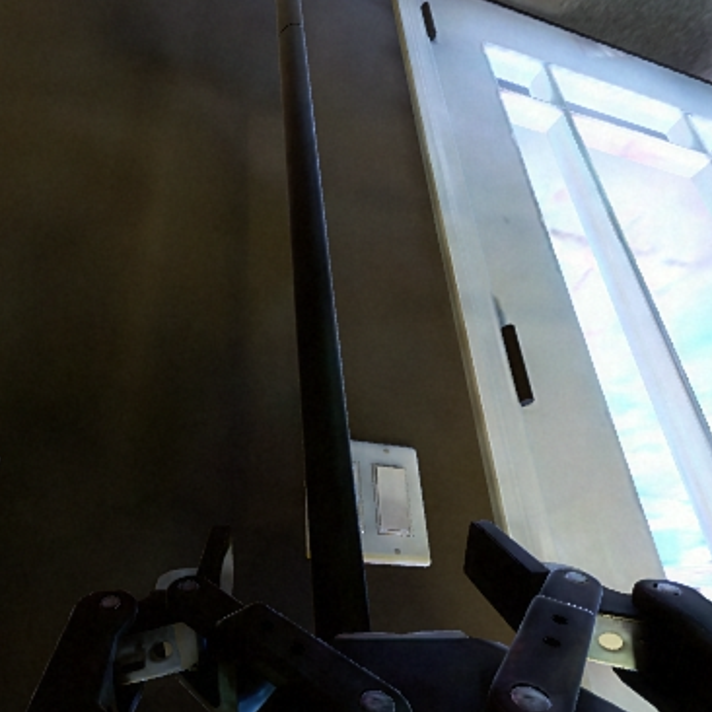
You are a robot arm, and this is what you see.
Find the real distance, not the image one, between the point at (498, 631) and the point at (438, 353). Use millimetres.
291
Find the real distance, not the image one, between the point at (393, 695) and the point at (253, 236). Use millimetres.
515
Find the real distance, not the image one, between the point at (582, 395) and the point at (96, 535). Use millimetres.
543
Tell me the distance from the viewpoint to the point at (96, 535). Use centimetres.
26.5
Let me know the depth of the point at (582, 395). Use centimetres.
57.4
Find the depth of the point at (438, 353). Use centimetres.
52.7
